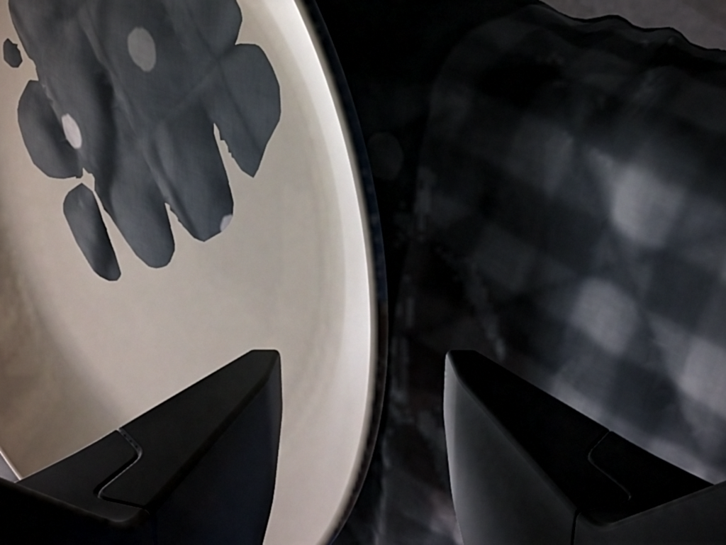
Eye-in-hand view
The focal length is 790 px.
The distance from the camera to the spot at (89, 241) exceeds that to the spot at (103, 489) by 6 inches.
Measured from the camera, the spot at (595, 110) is 5 inches away.
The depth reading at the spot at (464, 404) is 4 inches.
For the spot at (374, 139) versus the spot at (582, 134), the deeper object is the spot at (374, 139).
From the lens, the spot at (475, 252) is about 6 inches away.
